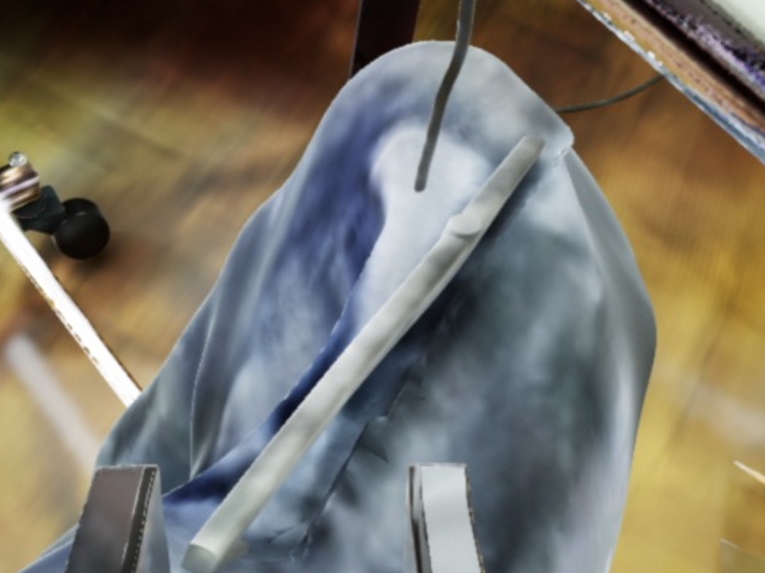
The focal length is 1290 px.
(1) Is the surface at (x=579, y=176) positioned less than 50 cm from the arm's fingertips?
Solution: yes
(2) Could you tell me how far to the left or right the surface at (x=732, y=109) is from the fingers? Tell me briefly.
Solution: About 5.8 cm right.
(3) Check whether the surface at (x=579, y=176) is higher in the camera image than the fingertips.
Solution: Yes.
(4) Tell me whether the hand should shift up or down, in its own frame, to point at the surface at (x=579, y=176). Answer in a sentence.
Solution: The gripper should go down.
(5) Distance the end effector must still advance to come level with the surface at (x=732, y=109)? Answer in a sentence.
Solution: I'd say 4.0 cm.
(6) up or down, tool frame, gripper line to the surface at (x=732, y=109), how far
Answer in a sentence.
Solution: Offset is 3.7 cm up.
